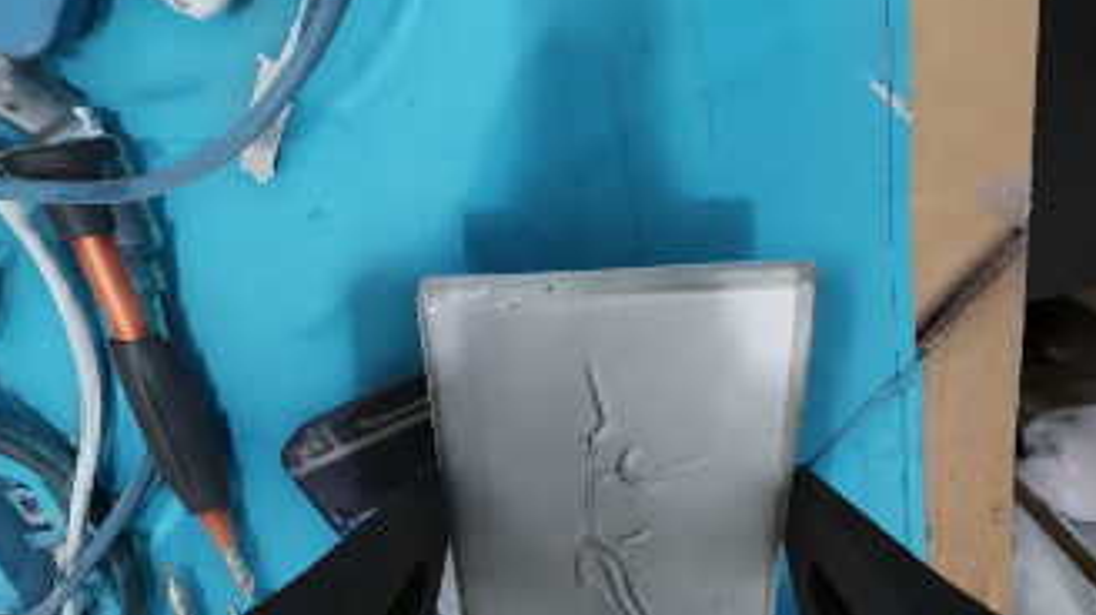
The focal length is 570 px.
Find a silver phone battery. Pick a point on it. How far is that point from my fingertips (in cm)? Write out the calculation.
Where the fingertips would meet: pixel (616, 492), depth: about 10.4 cm
Silver phone battery: pixel (673, 446), depth: about 9.5 cm
Forward = object depth - fingertip depth = 9.5 - 10.4 = -0.9 cm
Right of the fingertips: about 0.9 cm
Down from the fingertips: about -1.1 cm
Distance = sqrt(forward^2 + right^2 + down^2) = sqrt((-0.9)^2 + 0.9^2 + (-1.1)^2) = 1.7 cm
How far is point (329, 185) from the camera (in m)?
0.12
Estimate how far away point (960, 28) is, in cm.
11.3
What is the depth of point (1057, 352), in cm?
78.1
